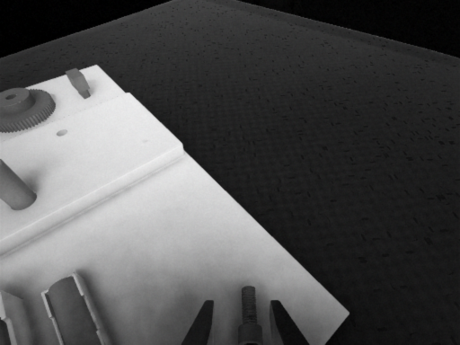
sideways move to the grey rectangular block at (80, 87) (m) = 0.166 to the left
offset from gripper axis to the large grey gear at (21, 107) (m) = 0.211 to the left; 0.069 up
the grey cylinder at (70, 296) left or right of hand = left
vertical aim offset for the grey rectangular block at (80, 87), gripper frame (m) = 0.086 up
